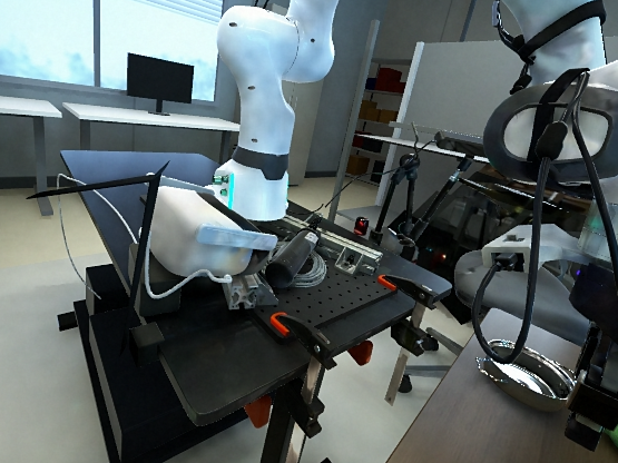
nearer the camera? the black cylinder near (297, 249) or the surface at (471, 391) The surface at (471, 391).
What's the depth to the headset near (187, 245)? Around 40.1 centimeters.
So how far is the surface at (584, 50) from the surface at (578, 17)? Around 3.5 centimeters.
